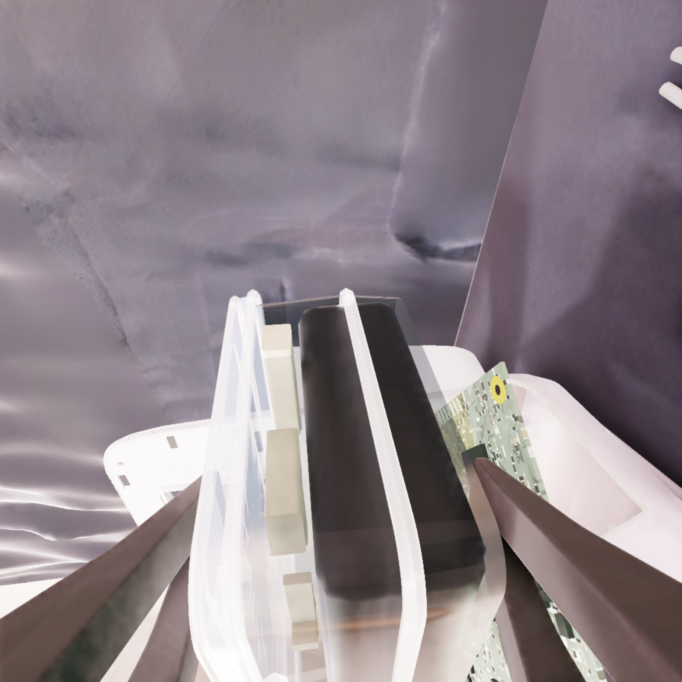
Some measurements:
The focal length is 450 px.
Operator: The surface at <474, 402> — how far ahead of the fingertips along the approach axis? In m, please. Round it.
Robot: 0.07 meters
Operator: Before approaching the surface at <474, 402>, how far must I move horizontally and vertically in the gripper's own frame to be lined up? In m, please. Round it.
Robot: Right 0.05 meters, then down 0.02 meters
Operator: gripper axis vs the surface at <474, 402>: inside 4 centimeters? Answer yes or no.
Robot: No
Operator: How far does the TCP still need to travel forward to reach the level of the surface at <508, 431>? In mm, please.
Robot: 42 millimeters
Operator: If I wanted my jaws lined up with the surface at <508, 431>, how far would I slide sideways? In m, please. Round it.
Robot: Right 0.06 meters
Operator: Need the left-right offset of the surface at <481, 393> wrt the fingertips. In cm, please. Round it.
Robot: Right 5 centimeters
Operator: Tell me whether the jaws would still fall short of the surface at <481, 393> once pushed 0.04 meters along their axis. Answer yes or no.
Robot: Yes
